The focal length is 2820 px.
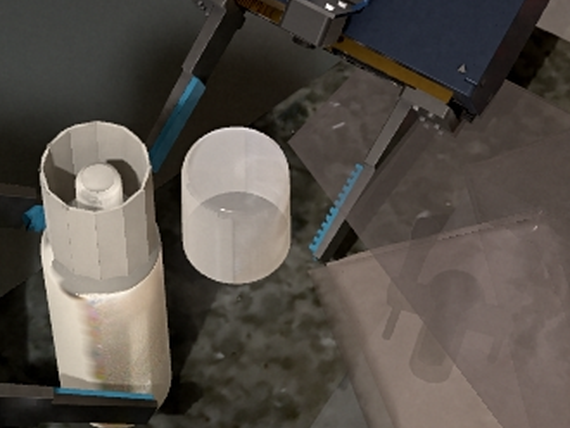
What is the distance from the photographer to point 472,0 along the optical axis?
1.326m

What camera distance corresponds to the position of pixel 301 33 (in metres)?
1.312

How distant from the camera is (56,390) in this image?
4.045 ft

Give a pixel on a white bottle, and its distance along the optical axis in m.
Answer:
(107, 283), 1.207 m

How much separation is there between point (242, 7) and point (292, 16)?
0.076 metres

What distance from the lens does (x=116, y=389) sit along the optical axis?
1280mm

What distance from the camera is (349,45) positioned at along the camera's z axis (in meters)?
1.337

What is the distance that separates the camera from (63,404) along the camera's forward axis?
1230 millimetres

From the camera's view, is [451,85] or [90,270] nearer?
[90,270]

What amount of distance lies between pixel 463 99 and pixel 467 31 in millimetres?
32

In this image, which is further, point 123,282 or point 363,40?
point 363,40

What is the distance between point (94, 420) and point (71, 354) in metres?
0.034

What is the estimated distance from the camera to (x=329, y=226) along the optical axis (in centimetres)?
132.8

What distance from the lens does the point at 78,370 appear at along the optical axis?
127.2 cm

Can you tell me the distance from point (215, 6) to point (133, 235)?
206 millimetres

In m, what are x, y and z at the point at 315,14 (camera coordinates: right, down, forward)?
(0.014, -0.092, 1.308)

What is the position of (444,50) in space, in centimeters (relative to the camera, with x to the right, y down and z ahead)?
(7.5, -7.6, 132.3)
